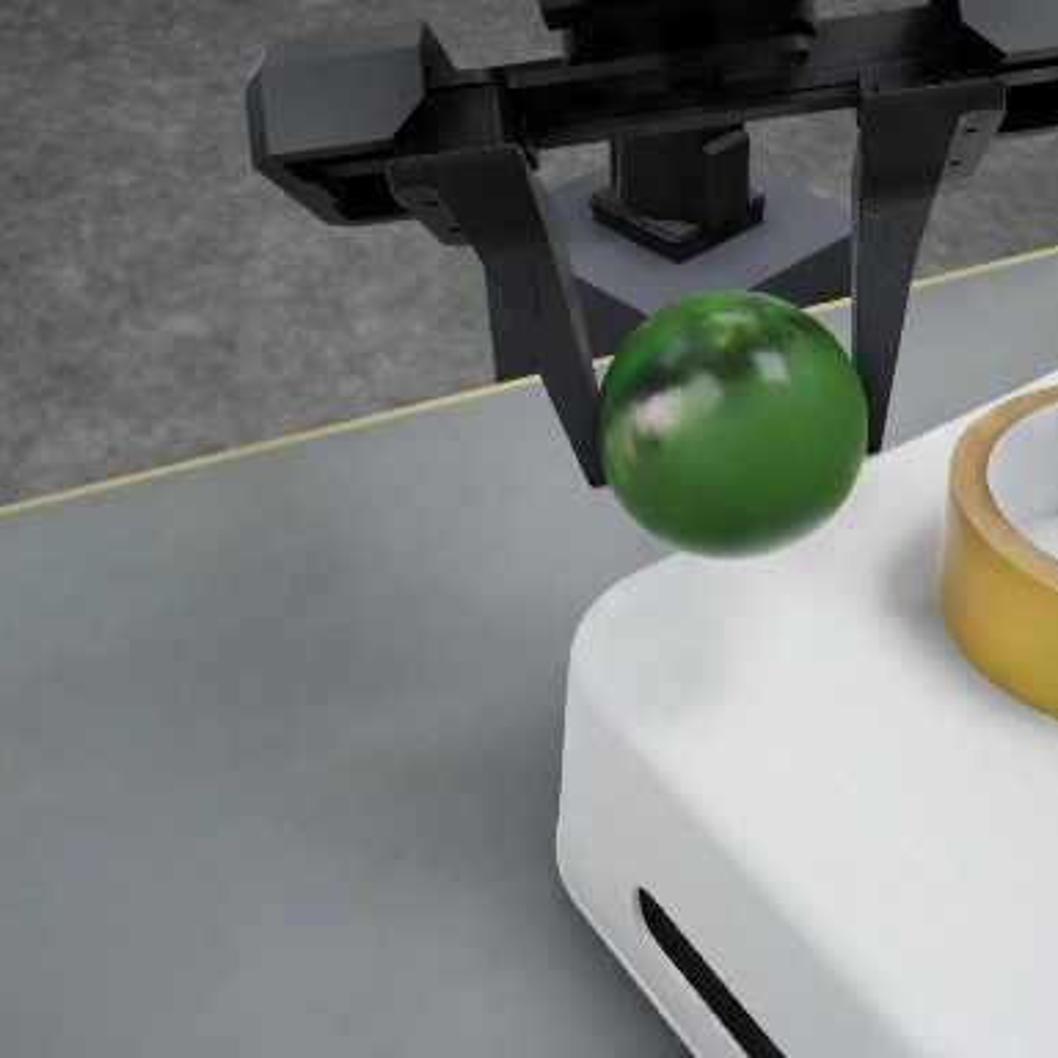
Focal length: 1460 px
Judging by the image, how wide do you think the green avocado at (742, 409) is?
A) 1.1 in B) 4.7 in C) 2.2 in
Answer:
C) 2.2 in
